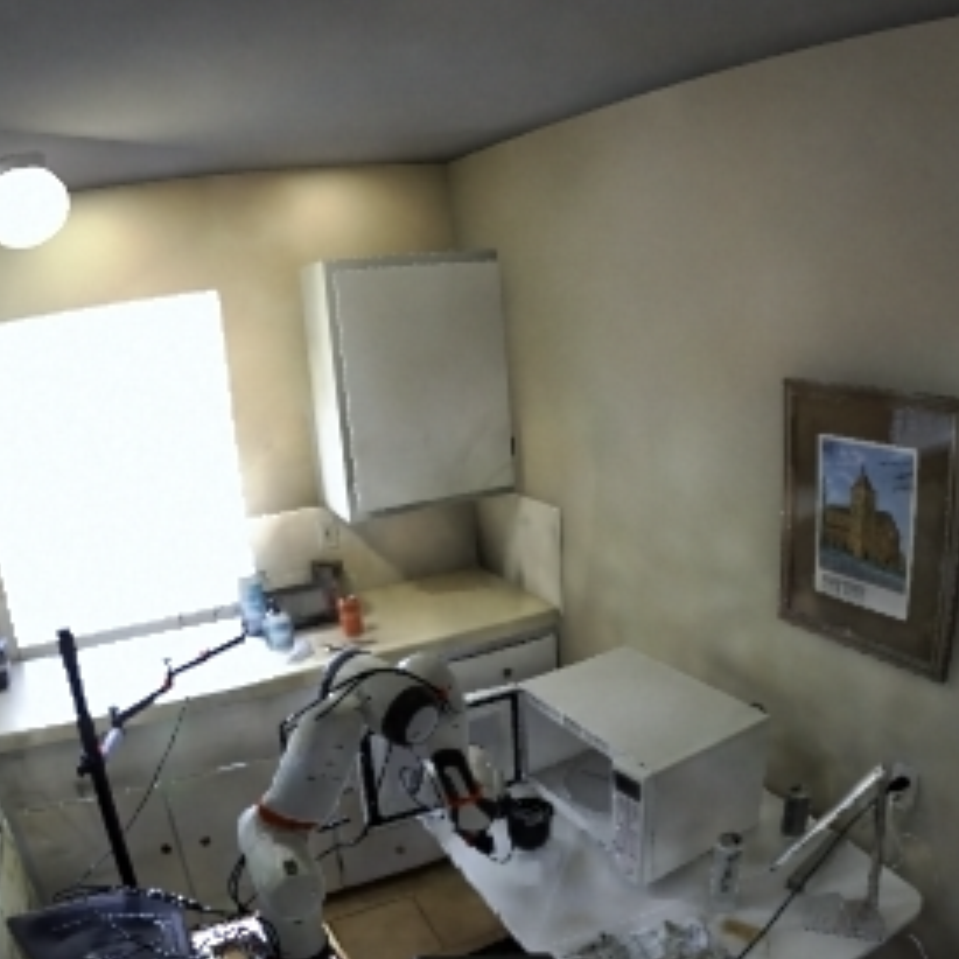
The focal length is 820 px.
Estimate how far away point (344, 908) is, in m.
2.717
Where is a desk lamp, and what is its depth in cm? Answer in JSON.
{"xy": [866, 925], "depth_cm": 139.1}
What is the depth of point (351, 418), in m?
2.565
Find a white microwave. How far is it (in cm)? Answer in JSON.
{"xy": [687, 796], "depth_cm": 162.6}
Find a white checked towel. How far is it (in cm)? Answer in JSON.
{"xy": [663, 953], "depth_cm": 138.9}
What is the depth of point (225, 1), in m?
1.035
